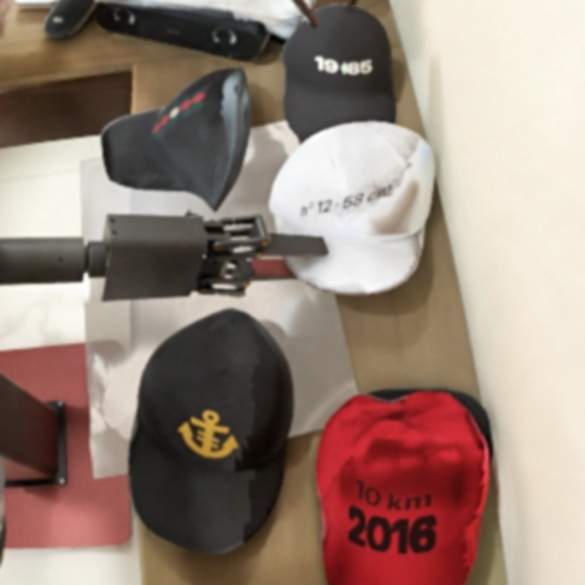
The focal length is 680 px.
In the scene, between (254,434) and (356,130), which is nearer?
(254,434)

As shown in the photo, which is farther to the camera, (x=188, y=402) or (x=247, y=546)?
(x=247, y=546)

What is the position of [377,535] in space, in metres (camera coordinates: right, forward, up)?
(0.080, 0.599, -0.227)

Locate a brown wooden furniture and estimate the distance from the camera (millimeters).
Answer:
(107, 92), 945 millimeters

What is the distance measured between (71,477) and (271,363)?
94.7 centimetres

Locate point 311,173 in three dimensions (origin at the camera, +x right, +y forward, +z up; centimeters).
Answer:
(2.1, 73.6, 13.1)

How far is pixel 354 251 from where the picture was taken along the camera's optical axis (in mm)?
718

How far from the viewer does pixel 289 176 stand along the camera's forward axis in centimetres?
75.4

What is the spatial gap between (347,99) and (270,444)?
43.2cm

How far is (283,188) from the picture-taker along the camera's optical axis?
75.7 centimetres

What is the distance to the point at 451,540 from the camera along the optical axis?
59.5 centimetres

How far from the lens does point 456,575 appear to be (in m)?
0.590

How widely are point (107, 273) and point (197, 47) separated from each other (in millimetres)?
418

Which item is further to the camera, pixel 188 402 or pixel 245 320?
pixel 245 320

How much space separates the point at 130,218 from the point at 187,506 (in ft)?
0.915

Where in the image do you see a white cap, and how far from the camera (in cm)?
[345,175], 71.8 cm

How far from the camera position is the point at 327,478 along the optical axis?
0.655m

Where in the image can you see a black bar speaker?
[169, 23]

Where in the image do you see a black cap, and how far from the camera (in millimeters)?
(183, 418), 612 millimeters

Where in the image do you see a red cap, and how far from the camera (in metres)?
[392,504], 0.609 metres

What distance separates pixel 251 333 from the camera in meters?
0.642

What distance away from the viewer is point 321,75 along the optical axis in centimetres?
80.8
